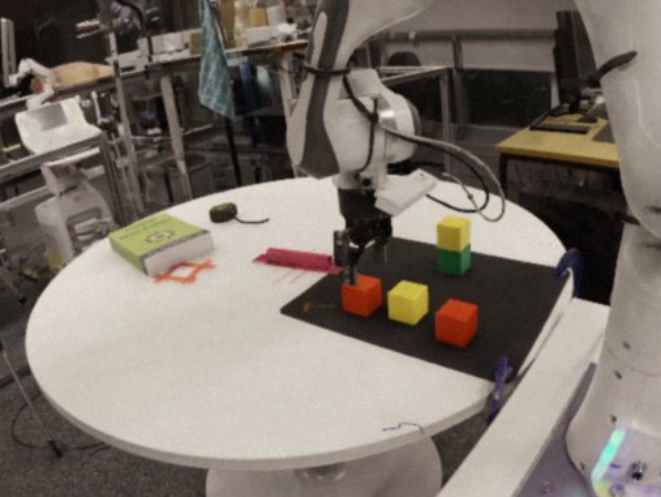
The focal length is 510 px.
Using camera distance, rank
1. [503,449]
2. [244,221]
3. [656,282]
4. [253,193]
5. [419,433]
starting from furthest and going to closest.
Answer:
[253,193]
[244,221]
[419,433]
[503,449]
[656,282]

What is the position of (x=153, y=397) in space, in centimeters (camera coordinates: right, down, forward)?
(-26.2, 22.2, 70.8)

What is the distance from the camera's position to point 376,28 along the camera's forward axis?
0.524m

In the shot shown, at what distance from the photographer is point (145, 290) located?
1034 mm

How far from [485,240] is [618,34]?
31.83 inches

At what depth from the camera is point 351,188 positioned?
76.8 centimetres

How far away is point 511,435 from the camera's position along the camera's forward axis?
0.546 meters

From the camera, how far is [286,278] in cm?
102.3

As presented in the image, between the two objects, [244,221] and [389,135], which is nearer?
[389,135]

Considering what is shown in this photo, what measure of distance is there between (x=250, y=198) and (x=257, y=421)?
0.963 metres

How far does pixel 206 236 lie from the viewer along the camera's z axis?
3.837ft

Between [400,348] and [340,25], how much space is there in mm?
474

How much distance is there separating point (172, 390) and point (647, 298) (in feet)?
2.077

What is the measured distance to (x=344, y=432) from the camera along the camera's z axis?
618mm

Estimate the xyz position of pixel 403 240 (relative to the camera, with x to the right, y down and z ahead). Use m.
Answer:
(0.162, -0.017, 1.126)

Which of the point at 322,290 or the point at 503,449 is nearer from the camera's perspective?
the point at 503,449

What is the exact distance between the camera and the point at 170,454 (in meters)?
0.604
